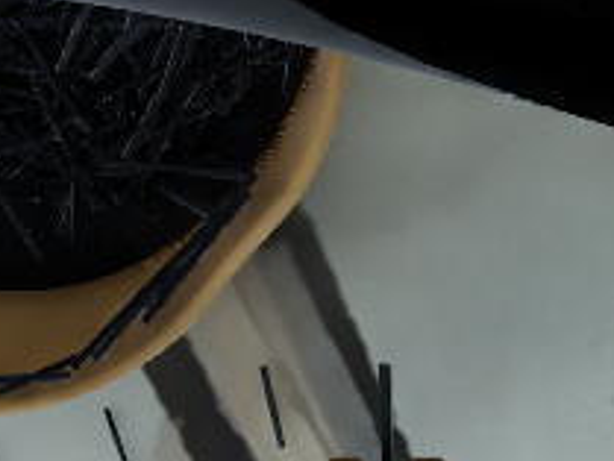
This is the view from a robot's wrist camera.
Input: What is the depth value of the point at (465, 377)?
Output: The range from the camera to the point at (465, 377) is 6.3 in.
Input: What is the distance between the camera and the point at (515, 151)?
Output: The point at (515, 151) has a depth from the camera of 5.6 in.
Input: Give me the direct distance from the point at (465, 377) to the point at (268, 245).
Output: The straight-line distance between the point at (465, 377) and the point at (268, 245) is 1.9 in.
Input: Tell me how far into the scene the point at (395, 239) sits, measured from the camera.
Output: In this image, the depth of the point at (395, 239) is roughly 6.0 in.
